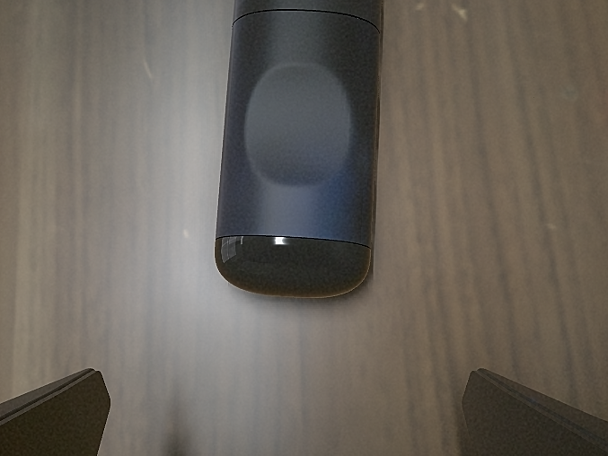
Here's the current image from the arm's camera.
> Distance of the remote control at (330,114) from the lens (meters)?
0.152
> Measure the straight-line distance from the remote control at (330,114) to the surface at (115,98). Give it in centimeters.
6.7
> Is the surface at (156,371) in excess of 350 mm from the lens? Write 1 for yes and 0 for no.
0
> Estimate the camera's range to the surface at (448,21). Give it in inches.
7.0
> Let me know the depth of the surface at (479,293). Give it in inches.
6.5
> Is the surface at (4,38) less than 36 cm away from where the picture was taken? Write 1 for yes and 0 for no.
1
